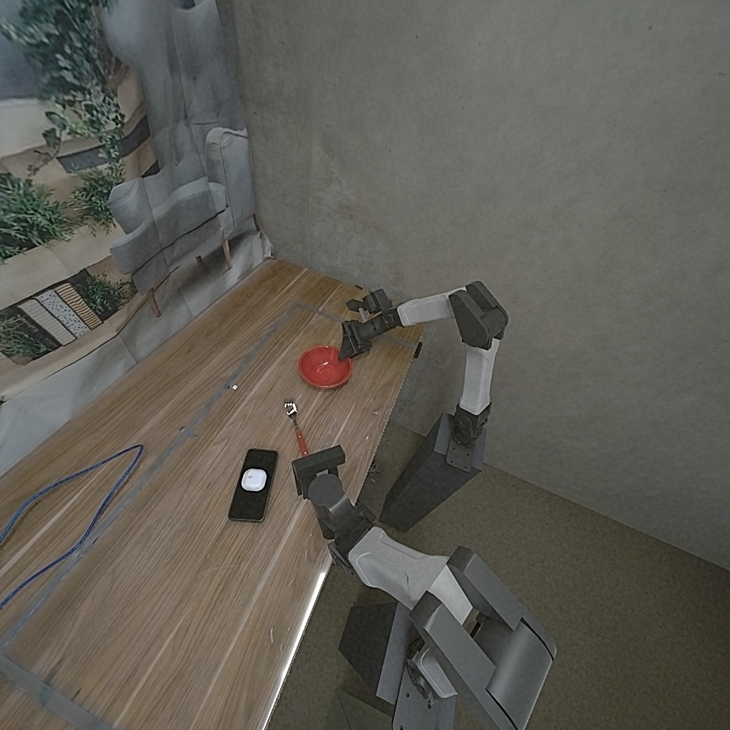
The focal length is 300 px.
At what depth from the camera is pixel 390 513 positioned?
136.9cm

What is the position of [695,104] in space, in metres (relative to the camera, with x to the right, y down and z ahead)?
(0.691, -0.545, 0.629)

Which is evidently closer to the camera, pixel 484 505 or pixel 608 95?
pixel 608 95

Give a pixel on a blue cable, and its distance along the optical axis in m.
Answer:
[139,445], 0.721 m

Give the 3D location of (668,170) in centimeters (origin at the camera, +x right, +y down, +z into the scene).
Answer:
(71.3, -45.7, 70.8)

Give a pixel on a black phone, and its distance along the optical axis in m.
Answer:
(257,500), 0.684 m

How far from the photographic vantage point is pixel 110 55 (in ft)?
1.786

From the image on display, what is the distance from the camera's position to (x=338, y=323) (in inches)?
43.99

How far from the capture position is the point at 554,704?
1.191 metres

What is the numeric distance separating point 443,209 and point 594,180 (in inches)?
15.12

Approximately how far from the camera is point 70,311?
2.153 feet

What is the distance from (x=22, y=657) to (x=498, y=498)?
1.786 metres

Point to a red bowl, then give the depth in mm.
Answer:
(323, 362), 978 mm

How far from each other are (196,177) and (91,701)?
1137 mm

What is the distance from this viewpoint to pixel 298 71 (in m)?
0.850

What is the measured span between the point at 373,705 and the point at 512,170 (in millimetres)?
1856

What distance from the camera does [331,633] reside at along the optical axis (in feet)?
4.023

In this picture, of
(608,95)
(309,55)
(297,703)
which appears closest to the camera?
(608,95)

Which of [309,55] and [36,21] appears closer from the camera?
[36,21]

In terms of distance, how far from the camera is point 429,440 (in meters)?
0.982
